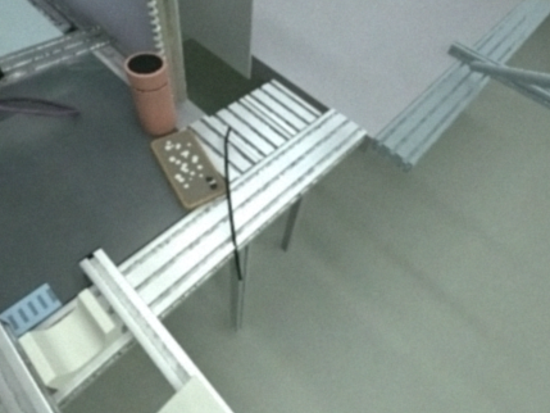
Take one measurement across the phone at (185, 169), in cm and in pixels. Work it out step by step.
True span ≈ 7.2 cm
Edges: (168, 179), (207, 157)
Span in the image = √((207 - 168)² + (179 - 157)²) = 45 px
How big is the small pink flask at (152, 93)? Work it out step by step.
True span ≈ 14.0 cm
Edges: (141, 52), (164, 133)
Span in the image = √((164 - 141)² + (133 - 52)²) = 84 px
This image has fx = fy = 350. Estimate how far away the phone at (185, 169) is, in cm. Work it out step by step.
Distance from the camera = focal length × true span / span in the image = 350 × 7.2 / 45 = 56.0 cm
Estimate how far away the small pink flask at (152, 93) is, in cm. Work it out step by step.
Distance from the camera = focal length × true span / span in the image = 350 × 14.0 / 84 = 58.3 cm
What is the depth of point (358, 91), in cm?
77.4
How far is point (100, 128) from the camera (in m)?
0.610
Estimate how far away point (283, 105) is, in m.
0.725
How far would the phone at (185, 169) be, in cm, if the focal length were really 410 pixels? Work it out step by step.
Distance from the camera = focal length × true span / span in the image = 410 × 7.2 / 45 = 65.6 cm
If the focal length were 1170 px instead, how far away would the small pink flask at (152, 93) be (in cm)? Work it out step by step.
Distance from the camera = focal length × true span / span in the image = 1170 × 14.0 / 84 = 195.0 cm
